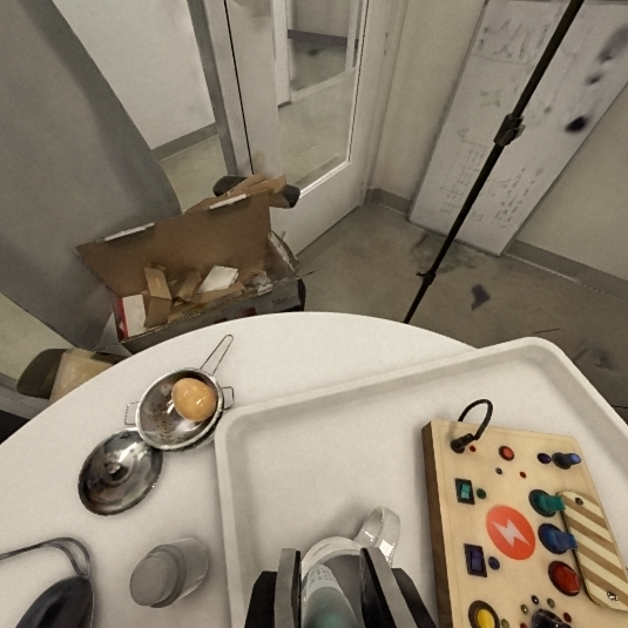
From the viewpoint of this photo, the surface at (237, 506) is 22.8 cm away.
Of the small bottle near (175, 571) and the surface at (416, 204), the one nearer the lens is the small bottle near (175, 571).
The range from the camera to the surface at (220, 233) is 67.7 cm.
The scene depth at the surface at (386, 473) is 27.2 cm.
Measured from the camera, the closer of the surface at (160, 459) and the surface at (562, 414) is the surface at (160, 459).
In this image, the depth of the surface at (621, 101) is roughly 120.5 cm.
